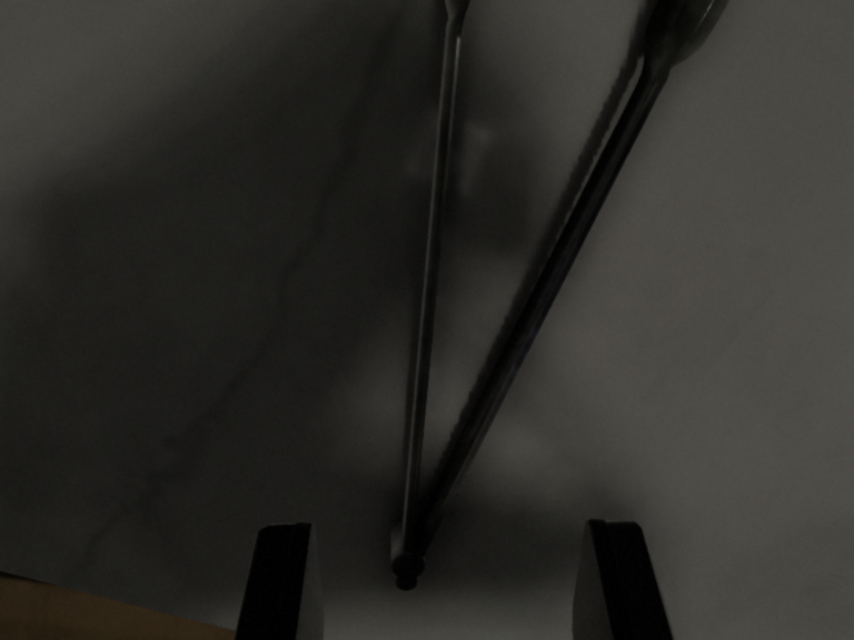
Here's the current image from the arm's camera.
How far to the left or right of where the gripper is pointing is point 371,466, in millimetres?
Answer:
left by 22
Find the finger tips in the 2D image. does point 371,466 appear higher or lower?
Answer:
higher
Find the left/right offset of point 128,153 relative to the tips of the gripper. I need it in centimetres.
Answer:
left by 9.2
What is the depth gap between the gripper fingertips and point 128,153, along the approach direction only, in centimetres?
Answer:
16.1
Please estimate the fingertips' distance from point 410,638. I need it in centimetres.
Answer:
22.6
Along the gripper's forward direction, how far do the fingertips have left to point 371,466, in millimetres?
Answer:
135
